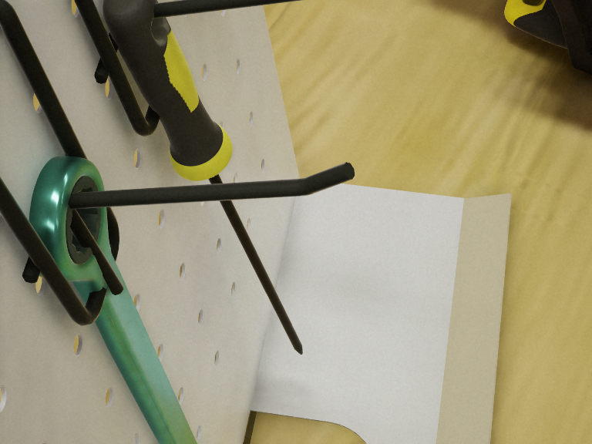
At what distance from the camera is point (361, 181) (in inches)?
18.40

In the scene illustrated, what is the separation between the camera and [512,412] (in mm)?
407

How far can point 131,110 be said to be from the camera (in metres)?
0.258

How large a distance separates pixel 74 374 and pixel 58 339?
1.3 centimetres

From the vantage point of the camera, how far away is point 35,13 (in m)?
0.216

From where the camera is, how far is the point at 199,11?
245mm

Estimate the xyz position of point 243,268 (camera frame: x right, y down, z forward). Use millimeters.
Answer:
(-18, 16, 385)

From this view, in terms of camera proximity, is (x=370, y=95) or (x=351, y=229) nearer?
(x=351, y=229)

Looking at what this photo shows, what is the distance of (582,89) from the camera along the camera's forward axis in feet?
1.608

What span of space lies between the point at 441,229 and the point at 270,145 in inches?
3.30

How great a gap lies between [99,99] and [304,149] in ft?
0.765

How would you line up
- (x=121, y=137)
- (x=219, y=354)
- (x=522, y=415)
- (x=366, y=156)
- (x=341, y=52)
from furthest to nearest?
(x=341, y=52) > (x=366, y=156) > (x=522, y=415) > (x=219, y=354) > (x=121, y=137)

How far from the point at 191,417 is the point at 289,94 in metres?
0.198

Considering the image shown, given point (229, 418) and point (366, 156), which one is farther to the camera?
point (366, 156)

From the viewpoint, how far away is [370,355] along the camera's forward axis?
420 millimetres

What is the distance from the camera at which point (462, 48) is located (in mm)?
507

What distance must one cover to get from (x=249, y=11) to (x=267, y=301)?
113mm

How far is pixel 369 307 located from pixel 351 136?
85 millimetres

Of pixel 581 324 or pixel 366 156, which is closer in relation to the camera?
pixel 581 324

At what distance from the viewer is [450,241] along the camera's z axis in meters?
0.447

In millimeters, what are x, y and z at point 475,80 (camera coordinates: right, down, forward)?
(79, -62, 496)

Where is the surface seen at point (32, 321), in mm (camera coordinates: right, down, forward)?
(-52, 20, 224)

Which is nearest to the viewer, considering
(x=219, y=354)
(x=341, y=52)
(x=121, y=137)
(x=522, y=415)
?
(x=121, y=137)
